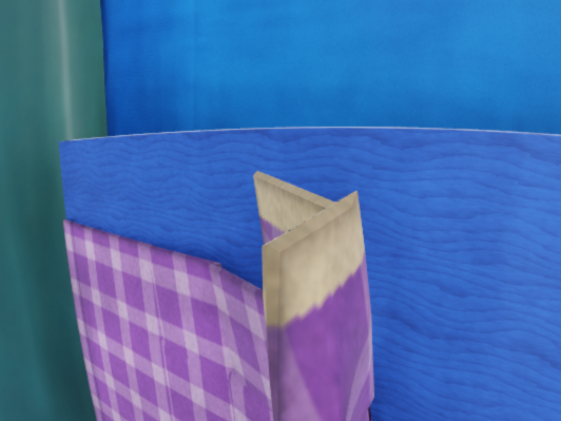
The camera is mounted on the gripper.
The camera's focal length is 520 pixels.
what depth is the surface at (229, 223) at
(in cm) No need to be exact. 29
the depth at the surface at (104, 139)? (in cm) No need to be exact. 36
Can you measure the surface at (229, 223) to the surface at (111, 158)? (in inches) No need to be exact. 5
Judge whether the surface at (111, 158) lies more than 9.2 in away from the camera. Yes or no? yes
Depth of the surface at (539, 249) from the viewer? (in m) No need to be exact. 0.17
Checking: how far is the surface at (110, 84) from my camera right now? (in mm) 527
